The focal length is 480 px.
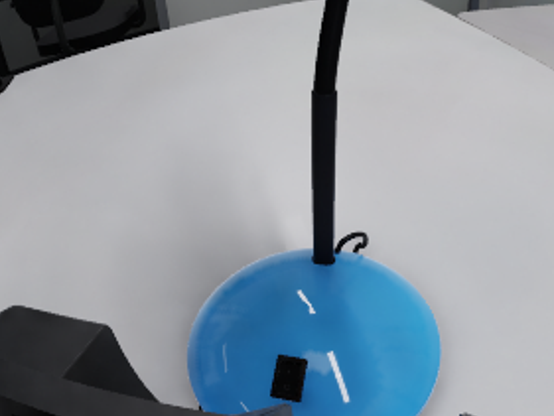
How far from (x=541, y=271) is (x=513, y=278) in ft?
0.070

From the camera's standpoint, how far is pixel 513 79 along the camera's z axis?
49.0cm

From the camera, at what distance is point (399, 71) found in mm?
534

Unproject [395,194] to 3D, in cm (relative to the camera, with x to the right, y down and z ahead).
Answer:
(9.1, -1.1, 36.2)

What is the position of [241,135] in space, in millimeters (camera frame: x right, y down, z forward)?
(-36, -70, 465)

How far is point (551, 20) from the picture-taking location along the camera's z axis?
25.53 inches

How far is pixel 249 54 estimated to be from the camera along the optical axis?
25.00 inches

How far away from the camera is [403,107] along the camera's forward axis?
466 mm

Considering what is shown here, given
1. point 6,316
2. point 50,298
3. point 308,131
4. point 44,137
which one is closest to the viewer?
point 6,316

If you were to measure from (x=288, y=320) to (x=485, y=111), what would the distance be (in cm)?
32.9

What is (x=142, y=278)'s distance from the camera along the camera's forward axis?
33.2cm

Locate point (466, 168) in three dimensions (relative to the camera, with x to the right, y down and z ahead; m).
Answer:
(0.156, -0.033, 0.373)

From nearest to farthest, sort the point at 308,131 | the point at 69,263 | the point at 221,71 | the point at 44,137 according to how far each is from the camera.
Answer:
the point at 69,263 < the point at 308,131 < the point at 44,137 < the point at 221,71

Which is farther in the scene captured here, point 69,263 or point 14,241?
point 14,241

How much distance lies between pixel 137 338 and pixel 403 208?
8.29 inches

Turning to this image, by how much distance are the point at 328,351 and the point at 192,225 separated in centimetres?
18.2

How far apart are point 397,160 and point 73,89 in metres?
0.485

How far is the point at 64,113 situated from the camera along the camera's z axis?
1.901 feet

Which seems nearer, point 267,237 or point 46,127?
point 267,237

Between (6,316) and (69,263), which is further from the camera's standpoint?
(69,263)

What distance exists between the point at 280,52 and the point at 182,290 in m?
0.411

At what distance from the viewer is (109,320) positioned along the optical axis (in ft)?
1.007

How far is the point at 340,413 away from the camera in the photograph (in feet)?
0.678
